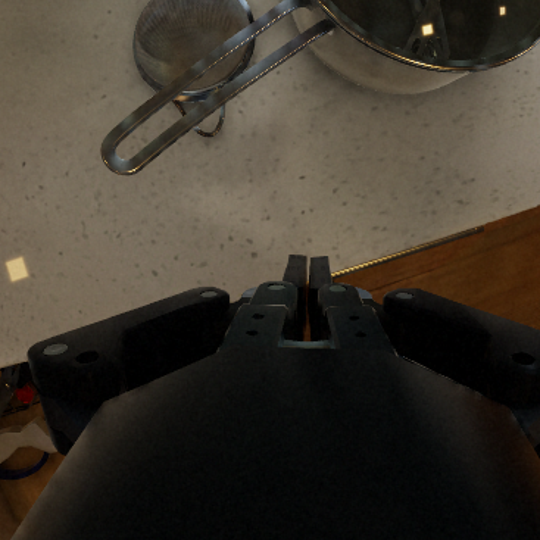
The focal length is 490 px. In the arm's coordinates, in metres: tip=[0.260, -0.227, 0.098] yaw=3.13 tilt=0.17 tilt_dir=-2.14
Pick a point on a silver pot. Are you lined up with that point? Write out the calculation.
Silver pot: at (349, 56)
Where the gripper would land: (288, 238)
Error right in the image ≈ 0.034 m
Error up in the image ≈ 0.116 m
Image right, in the arm's axes = (cos(yaw), sin(yaw)) = (cos(3.13), sin(3.13)) = (-1.000, 0.012)
Image up, in the arm's axes = (-sin(yaw), cos(yaw)) = (-0.012, -1.000)
Move = error right × image right + error up × image up = 0.034 × (-1.000, 0.012) + 0.116 × (-0.012, -1.000) = (-0.035, -0.116) m
Target = tip + move = (0.260, -0.227) + (-0.035, -0.116) = (0.225, -0.343) m
Distance to move = √((-0.035)² + (-0.116)²) = 0.121 m
Lined up (within 0.02 m)? 0.121 ≥ 0.02, so no
